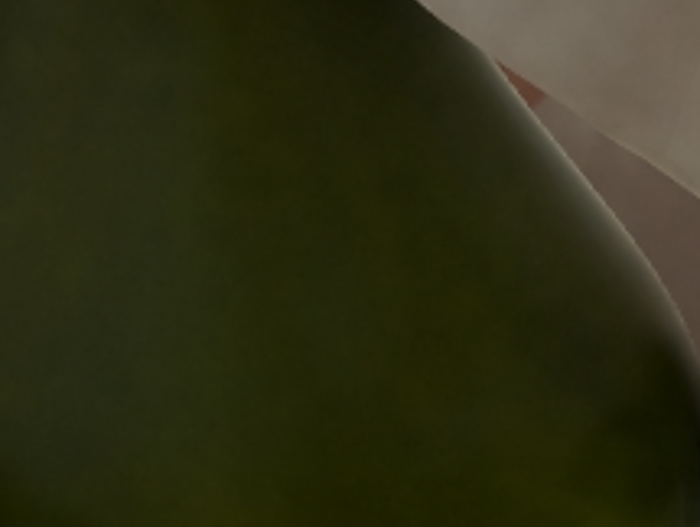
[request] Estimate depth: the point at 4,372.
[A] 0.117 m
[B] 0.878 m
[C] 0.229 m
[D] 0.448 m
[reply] A
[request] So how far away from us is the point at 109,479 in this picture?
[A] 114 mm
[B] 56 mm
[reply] A
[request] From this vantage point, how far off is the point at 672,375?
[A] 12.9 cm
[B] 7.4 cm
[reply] A
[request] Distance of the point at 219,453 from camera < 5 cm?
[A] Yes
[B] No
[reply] B
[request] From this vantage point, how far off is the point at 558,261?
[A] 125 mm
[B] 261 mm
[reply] A
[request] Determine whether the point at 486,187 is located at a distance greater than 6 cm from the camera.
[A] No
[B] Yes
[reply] B
